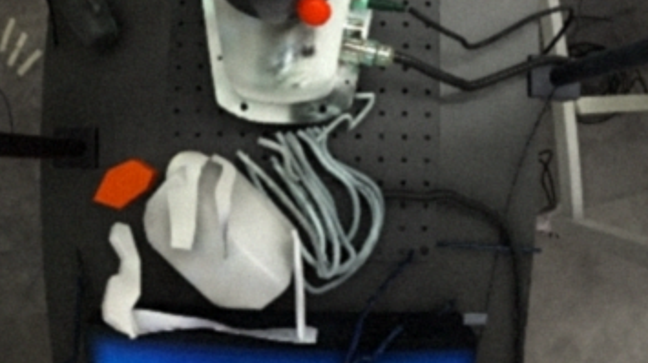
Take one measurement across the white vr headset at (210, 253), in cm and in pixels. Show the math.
True span ≈ 17.3 cm
Opposite edges: (209, 328), (213, 157)
Span in pixels = √((213 − 209)² + (328 − 157)²) = 171 px
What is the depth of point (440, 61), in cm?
58.7
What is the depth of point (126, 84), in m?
0.584
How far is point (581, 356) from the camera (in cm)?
148.2
